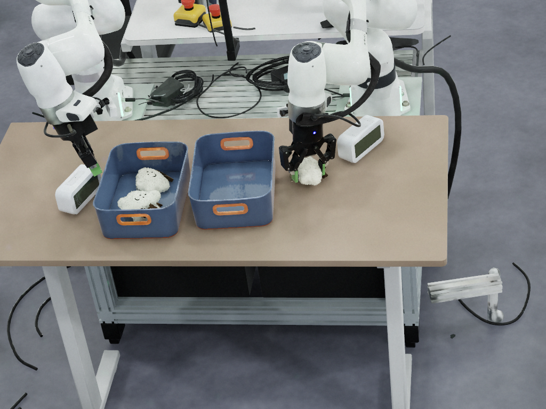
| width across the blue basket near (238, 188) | 21 cm |
